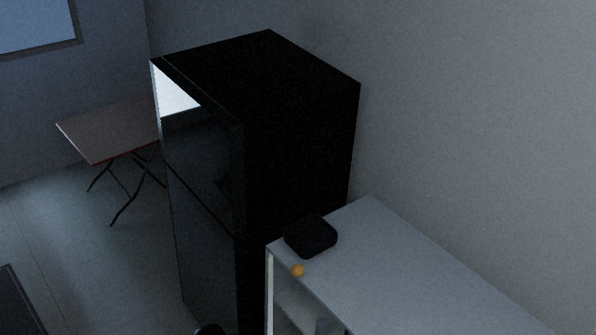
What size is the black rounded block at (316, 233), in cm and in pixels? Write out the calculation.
True size ≈ 18.9 cm
Opposite edges: (289, 246), (331, 226)
Size in pixels = √((331 − 289)² + (246 − 226)²) = 47 px
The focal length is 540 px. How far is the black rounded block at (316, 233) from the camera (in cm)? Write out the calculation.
Distance = focal length × true size / size in pixels = 540 × 18.9 / 47 = 217.1 cm
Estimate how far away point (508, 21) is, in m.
1.650
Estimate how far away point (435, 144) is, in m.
2.079
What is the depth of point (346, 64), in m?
2.343
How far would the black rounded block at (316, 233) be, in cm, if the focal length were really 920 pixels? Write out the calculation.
Distance = focal length × true size / size in pixels = 920 × 18.9 / 47 = 370.0 cm
